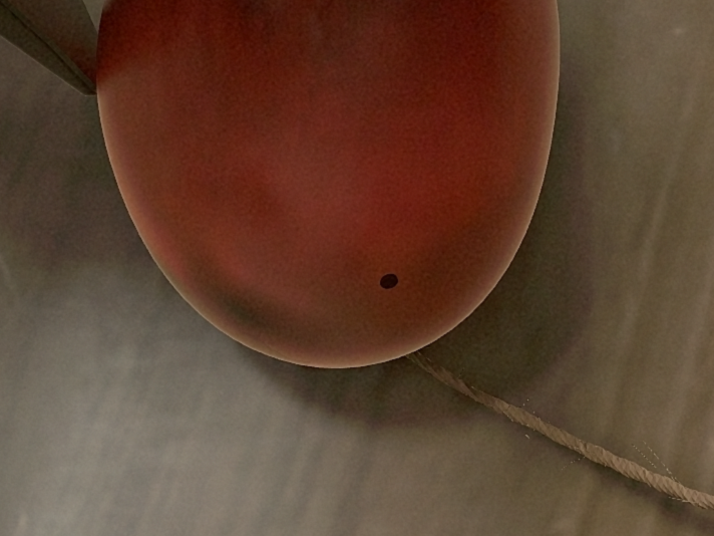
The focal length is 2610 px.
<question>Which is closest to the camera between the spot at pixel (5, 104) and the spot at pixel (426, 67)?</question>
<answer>spot at pixel (426, 67)</answer>
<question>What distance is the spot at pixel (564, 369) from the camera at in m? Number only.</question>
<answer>0.43</answer>
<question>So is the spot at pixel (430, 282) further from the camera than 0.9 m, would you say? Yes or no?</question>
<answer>no</answer>
